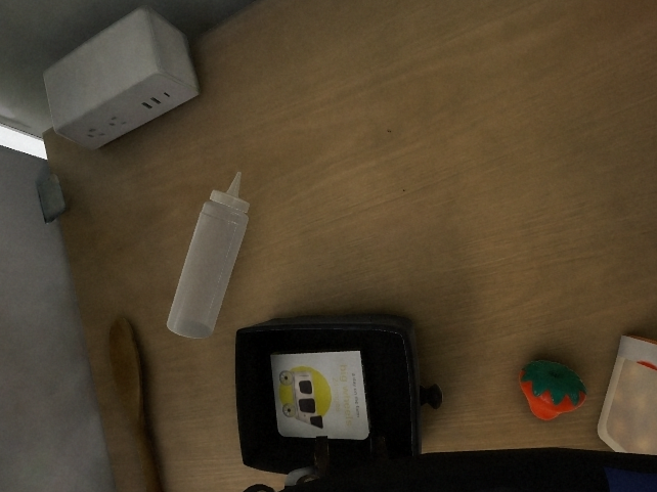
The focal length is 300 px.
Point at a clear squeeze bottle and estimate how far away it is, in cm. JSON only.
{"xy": [204, 310], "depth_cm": 33.1}
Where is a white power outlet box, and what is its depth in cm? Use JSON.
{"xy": [104, 83], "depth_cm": 34.5}
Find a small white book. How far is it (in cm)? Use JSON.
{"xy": [300, 395], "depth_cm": 31.9}
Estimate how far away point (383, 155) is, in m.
0.313
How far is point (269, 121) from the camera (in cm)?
35.0
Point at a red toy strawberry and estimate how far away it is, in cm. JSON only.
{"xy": [555, 379], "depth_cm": 24.2}
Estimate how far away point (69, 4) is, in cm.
33.2
